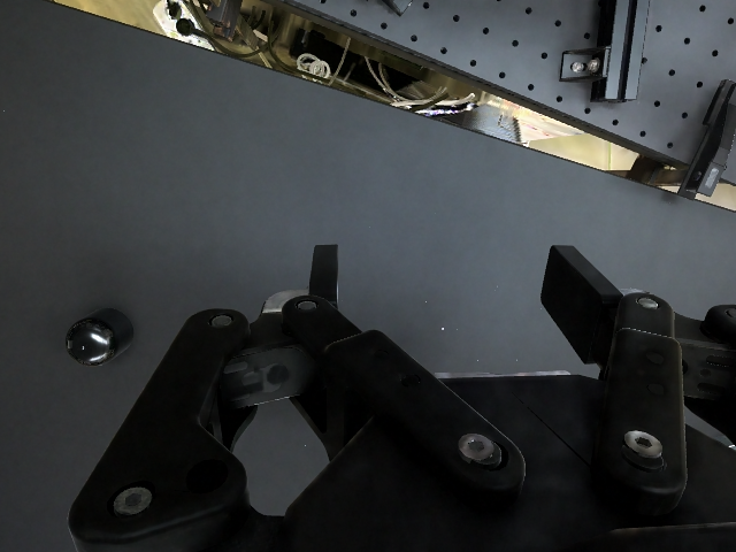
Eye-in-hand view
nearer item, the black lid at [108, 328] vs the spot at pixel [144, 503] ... the spot at pixel [144, 503]
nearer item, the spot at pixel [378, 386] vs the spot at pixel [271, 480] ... the spot at pixel [378, 386]
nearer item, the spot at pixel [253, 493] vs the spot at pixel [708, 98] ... the spot at pixel [708, 98]
